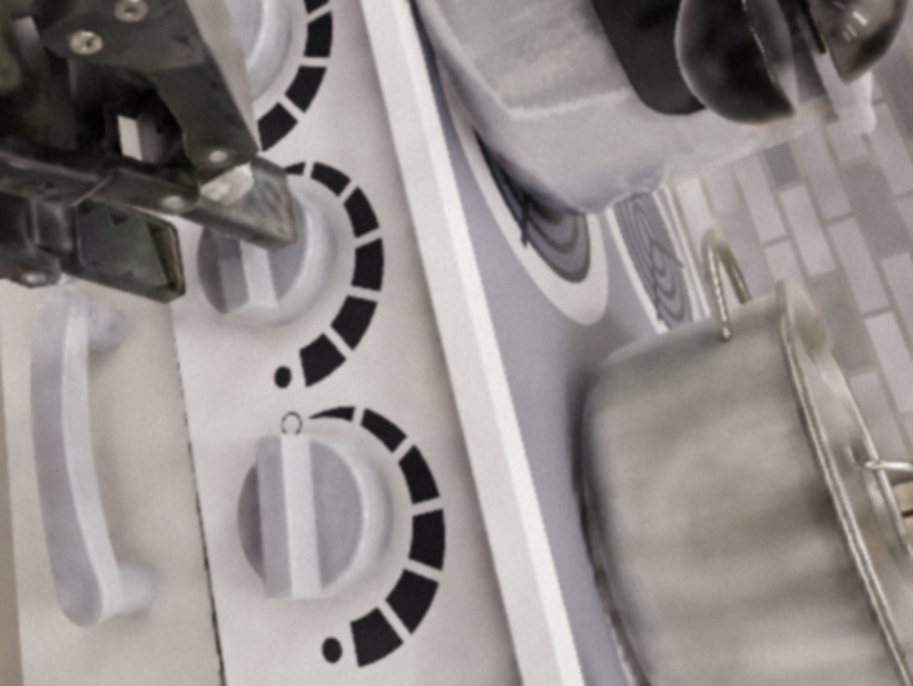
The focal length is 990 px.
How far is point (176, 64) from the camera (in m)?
0.164
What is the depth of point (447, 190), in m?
0.239
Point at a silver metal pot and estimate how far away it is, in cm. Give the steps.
Location: (740, 549)
Edges: (593, 525), (822, 452)
Span in the image = sqrt((822 - 593)^2 + (525 - 452)^2) = 240 px
Real span: about 5.2 cm
Distance from the camera = focal length * real span / span in the image = 990 * 5.2 / 240 = 21.4 cm
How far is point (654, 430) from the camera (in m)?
0.231
